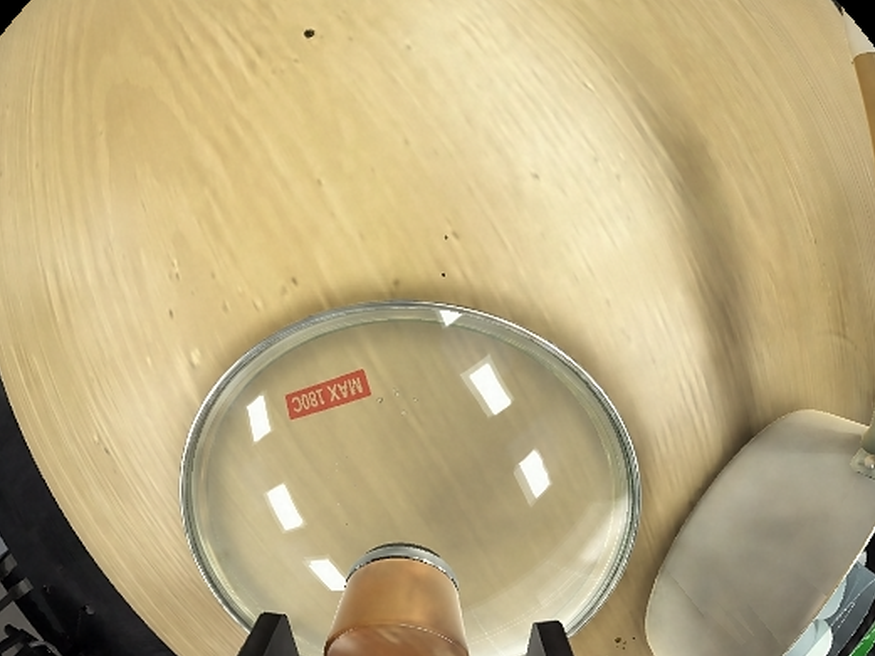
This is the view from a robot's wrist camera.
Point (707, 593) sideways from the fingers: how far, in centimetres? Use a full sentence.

The left-right offset of point (707, 593) with respect to the end effector is 11 cm right.

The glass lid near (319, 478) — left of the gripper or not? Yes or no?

Yes.

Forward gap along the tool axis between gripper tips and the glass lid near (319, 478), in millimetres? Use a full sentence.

Depth-wise, along the approach, the glass lid near (319, 478) lies in front of the fingers by 20 mm.

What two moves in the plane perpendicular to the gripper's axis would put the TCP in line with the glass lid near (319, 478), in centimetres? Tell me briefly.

Move 3 cm left and 4 cm up.

